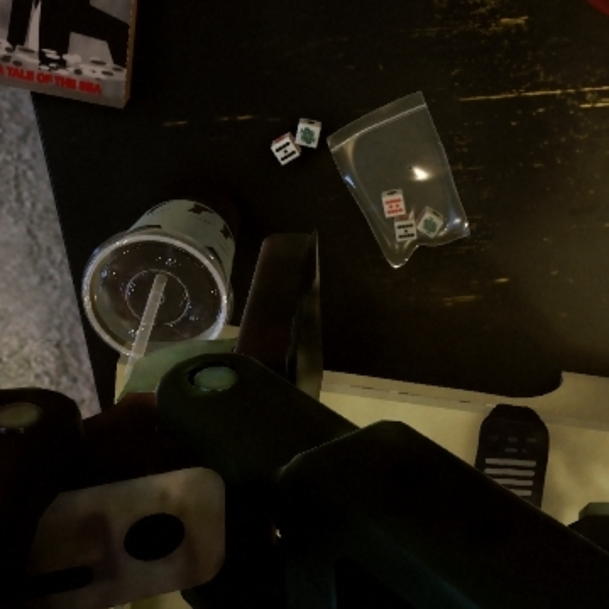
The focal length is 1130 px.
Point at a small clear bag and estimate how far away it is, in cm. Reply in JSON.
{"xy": [430, 212], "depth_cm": 83.6}
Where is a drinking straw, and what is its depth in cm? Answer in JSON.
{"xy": [141, 335], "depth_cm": 67.7}
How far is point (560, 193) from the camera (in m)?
0.850
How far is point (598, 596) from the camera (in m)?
0.078
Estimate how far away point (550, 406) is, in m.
0.858
